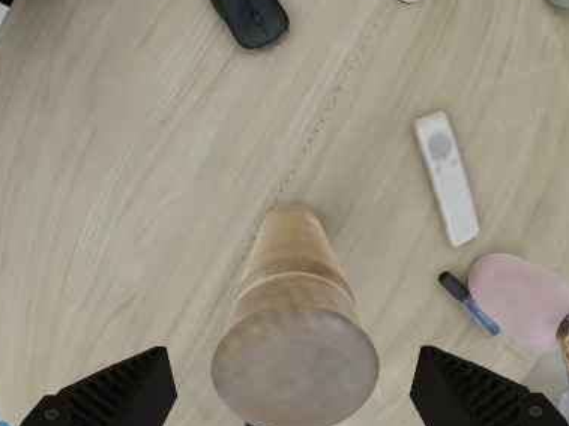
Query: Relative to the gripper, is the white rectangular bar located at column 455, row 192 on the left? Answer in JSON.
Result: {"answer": false}
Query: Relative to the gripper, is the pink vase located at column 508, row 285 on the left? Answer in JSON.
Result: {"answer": false}
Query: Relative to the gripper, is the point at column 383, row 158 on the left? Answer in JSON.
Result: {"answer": false}
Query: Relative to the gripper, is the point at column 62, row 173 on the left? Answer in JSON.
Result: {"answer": true}
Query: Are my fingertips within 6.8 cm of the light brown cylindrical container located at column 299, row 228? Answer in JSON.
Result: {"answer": false}
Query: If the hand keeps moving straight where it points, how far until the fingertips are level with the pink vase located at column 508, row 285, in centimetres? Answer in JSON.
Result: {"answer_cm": 10.9}
